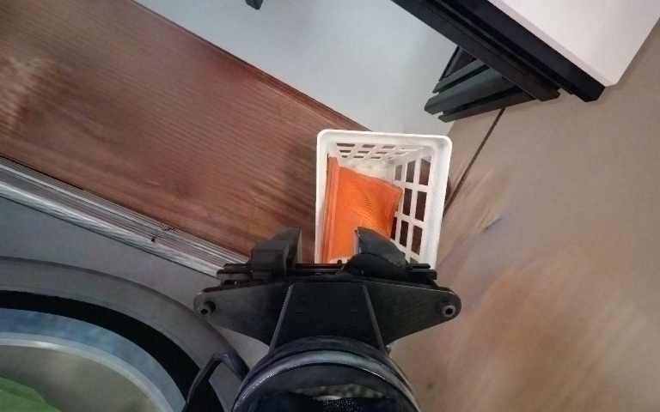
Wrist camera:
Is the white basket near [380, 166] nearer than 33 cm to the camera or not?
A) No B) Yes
B
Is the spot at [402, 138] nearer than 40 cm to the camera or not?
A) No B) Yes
B
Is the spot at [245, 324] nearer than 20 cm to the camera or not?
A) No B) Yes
B
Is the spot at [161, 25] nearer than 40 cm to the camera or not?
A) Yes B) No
A
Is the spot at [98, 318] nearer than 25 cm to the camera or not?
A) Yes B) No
A
